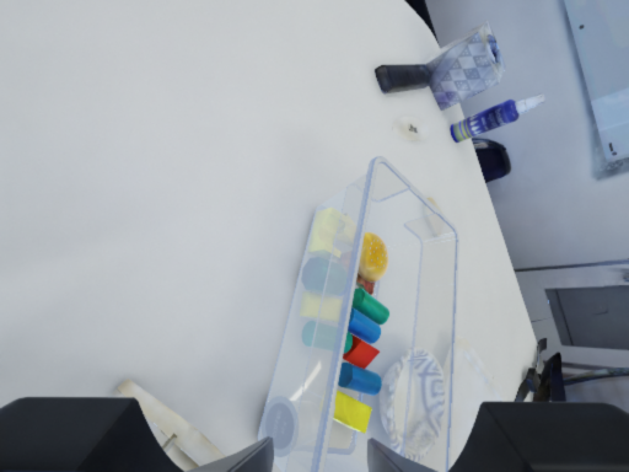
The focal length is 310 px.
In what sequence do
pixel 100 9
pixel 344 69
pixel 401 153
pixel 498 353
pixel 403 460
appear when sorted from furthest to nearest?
pixel 498 353 > pixel 401 153 > pixel 344 69 > pixel 100 9 > pixel 403 460

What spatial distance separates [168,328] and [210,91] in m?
0.251

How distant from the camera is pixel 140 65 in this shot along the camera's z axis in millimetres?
297

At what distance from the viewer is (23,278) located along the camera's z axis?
0.219 metres

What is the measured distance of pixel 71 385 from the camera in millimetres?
227

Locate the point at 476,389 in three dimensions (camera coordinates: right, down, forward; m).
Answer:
(0.297, 0.282, 0.574)

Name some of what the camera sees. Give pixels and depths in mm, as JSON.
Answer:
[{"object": "yellow block", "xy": [348, 411], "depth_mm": 374}, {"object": "blue cylinder", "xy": [364, 379], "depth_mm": 384}, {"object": "red block", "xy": [364, 353], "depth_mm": 388}, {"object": "blue spray bottle", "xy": [506, 110], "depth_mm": 687}]

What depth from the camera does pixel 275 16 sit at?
1.416ft

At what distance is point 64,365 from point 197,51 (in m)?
0.322

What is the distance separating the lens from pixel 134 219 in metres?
0.272

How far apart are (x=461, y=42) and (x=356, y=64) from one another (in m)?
0.277

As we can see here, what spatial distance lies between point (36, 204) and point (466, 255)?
75.0cm

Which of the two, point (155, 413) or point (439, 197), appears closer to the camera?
point (155, 413)

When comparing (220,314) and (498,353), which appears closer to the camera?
(220,314)

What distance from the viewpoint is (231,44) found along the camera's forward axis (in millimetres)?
373

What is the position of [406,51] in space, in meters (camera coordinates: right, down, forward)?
(0.203, -0.409, 0.690)

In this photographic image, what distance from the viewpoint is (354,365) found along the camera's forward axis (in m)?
0.388

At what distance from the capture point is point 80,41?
26.7cm
